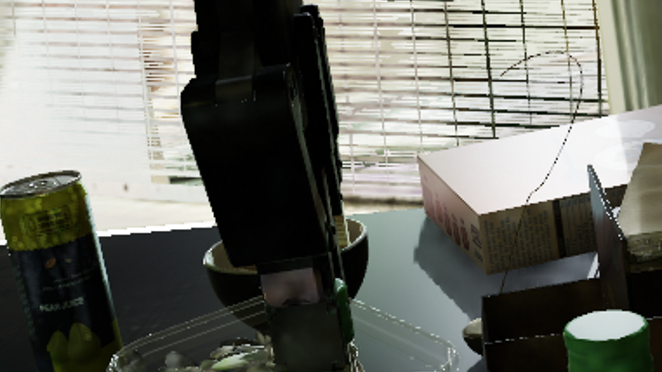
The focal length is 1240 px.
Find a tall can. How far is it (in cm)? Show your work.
Location: (59, 263)
Endpoints: (19, 297), (107, 275)
Size in pixels = sqrt((107 - 19)^2 + (297 - 275)^2) = 91 px
Physical size: about 5.7 cm
Distance = focal length * physical size / size in pixels = 1240 * 5.7 / 91 = 77.7 cm
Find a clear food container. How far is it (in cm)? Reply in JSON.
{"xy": [211, 334], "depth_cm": 72.0}
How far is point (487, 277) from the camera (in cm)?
91.8
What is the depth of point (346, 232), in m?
0.85
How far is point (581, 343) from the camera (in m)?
0.36
